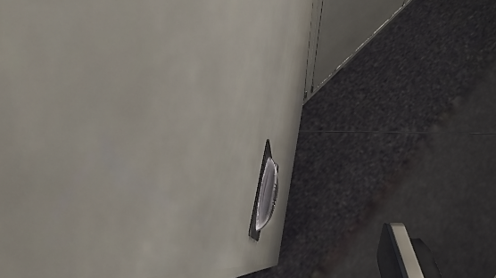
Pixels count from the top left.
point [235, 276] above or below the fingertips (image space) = below
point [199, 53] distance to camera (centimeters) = 10.7
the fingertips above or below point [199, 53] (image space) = below
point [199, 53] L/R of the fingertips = left
